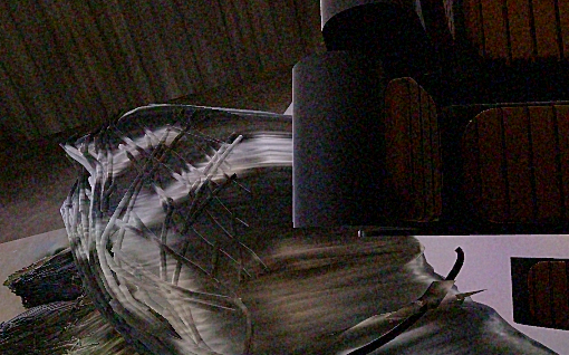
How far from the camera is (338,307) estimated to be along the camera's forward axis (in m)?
0.108

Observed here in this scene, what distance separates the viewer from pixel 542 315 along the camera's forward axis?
0.365 feet

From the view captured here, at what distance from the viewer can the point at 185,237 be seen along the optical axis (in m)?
0.106

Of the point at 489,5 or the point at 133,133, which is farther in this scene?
the point at 133,133

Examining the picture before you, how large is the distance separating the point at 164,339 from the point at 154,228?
2.9 cm

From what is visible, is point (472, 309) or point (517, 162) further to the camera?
point (472, 309)

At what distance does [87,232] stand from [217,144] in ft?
0.149

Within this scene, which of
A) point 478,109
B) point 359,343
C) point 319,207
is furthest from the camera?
point 359,343

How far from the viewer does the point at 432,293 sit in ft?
0.332

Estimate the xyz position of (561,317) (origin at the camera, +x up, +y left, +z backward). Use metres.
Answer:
(-0.038, -0.075, -0.108)

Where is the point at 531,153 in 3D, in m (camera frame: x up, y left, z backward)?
(0.004, -0.037, -0.060)

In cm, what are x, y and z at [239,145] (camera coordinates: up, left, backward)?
(1.0, 1.5, -13.3)

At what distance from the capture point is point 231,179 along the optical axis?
12.1 centimetres

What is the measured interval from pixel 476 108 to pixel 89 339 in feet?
0.979

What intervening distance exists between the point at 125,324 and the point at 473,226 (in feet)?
0.268

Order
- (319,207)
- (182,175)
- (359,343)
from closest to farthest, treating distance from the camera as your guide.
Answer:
(319,207) < (359,343) < (182,175)

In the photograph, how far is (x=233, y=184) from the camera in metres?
0.120

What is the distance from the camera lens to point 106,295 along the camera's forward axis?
0.329 ft

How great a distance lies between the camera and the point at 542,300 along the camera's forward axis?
11.2 cm

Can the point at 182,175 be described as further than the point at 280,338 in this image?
Yes

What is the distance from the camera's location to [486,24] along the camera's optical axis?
63 mm

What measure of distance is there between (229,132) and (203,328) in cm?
6.6
